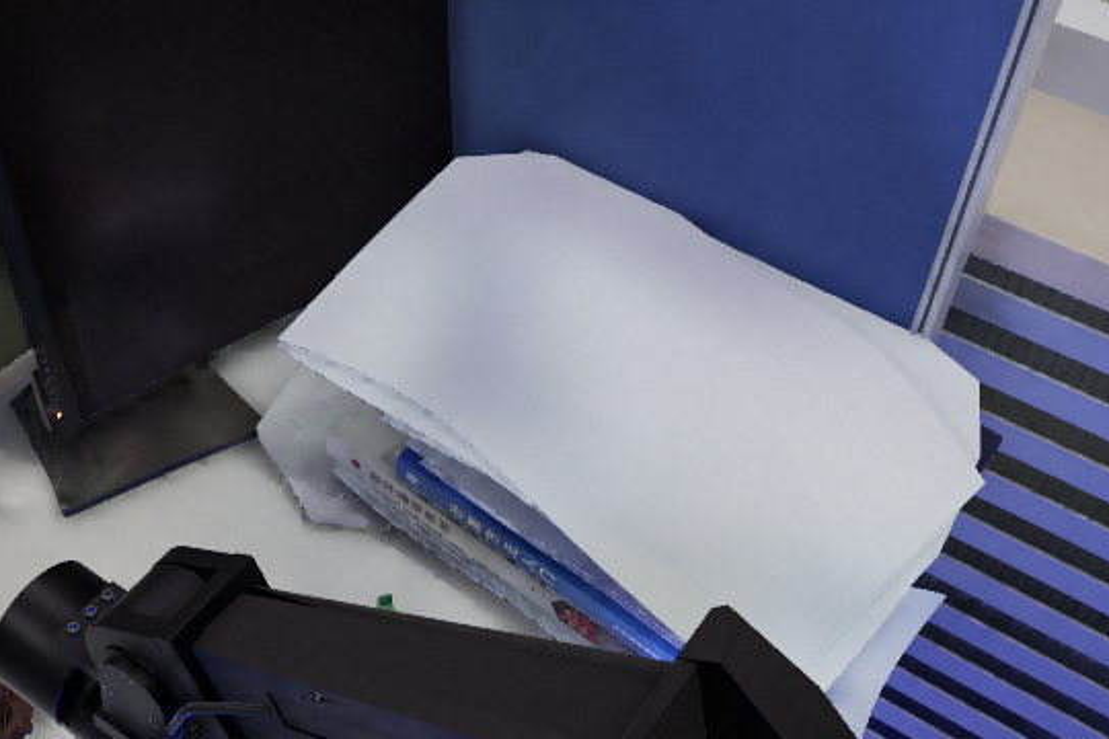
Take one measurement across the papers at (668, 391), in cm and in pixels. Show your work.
Physical span ≈ 40.1 cm
Opposite edges: (409, 203), (921, 574)
Span in pixels = √((921 − 409)² + (574 − 203)²) = 632 px
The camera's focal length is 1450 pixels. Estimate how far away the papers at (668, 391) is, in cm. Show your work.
Distance = focal length × physical span / span in pixels = 1450 × 40.1 / 632 = 92.0 cm
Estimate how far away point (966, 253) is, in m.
0.879
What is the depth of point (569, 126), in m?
0.989
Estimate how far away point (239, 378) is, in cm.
103.9
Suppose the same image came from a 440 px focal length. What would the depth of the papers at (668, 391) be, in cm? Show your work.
Distance = focal length × physical span / span in pixels = 440 × 40.1 / 632 = 27.9 cm
